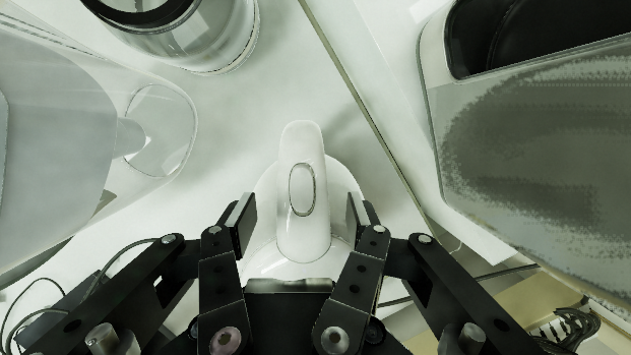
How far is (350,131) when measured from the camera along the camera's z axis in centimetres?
36.8

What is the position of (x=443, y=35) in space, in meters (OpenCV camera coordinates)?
(0.095, -0.106, 0.174)

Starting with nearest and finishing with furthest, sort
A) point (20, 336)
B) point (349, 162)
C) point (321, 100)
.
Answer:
1. point (321, 100)
2. point (349, 162)
3. point (20, 336)

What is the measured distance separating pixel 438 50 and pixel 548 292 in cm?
35.2

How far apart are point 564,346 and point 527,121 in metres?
0.320

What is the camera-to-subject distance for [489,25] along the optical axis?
0.176 metres

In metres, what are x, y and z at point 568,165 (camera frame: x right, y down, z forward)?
(0.121, -0.006, 0.112)

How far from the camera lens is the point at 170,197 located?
1.274 ft

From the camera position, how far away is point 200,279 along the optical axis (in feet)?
0.241

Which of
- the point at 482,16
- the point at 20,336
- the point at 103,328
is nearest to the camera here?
the point at 103,328

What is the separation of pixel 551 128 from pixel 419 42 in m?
0.140

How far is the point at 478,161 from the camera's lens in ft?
0.578

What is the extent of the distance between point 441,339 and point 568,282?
12.0 cm

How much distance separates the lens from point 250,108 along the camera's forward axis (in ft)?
1.171

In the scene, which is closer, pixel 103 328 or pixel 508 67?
pixel 103 328

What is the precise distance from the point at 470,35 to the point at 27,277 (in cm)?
75.0

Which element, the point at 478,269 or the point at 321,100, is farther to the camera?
the point at 478,269

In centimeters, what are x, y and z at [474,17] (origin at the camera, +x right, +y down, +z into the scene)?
(11.8, -11.9, 17.5)

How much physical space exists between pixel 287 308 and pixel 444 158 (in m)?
0.210

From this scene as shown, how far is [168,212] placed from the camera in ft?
1.294

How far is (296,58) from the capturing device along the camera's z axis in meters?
0.342

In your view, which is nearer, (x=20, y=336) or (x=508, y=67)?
(x=508, y=67)

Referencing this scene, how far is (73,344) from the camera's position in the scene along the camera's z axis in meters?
0.061
